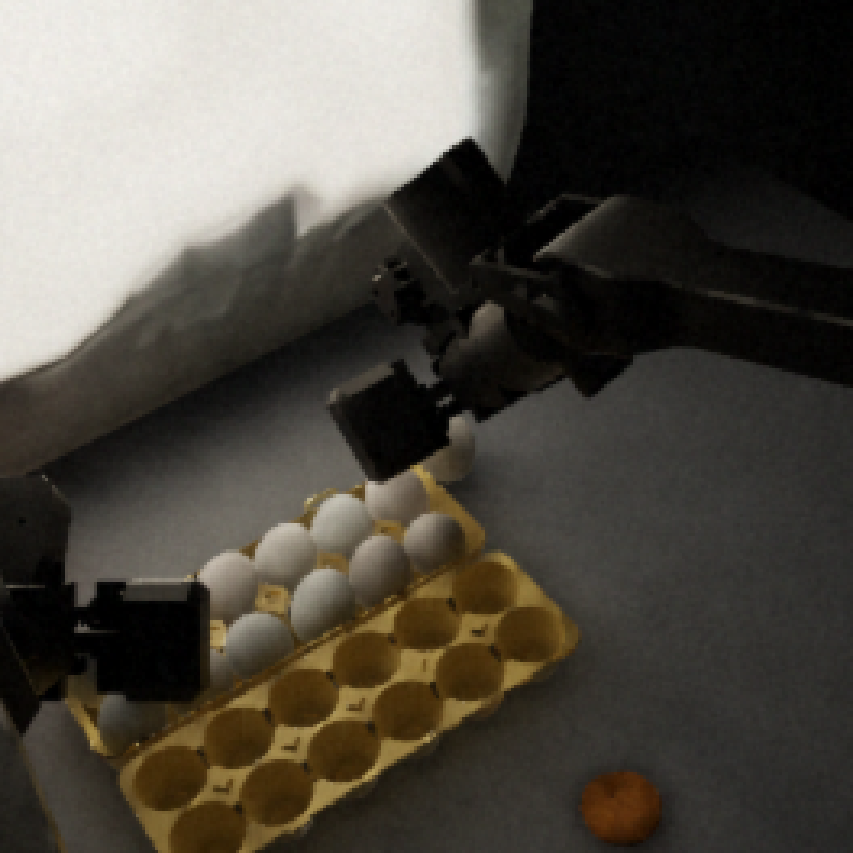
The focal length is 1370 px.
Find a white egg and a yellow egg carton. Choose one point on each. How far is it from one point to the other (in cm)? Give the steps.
White egg: at (431, 541), depth: about 84.2 cm
Yellow egg carton: at (508, 612), depth: about 82.1 cm
Difference across the image: about 6.2 cm
Depth difference = 84.2 - 82.1 = 2.1 cm
Distance = sqrt(difference across the image^2 + depth difference^2) = sqrt(6.2^2 + 2.1^2) = 6.5 cm
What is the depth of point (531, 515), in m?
0.92
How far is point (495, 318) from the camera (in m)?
0.72
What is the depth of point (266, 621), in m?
0.81
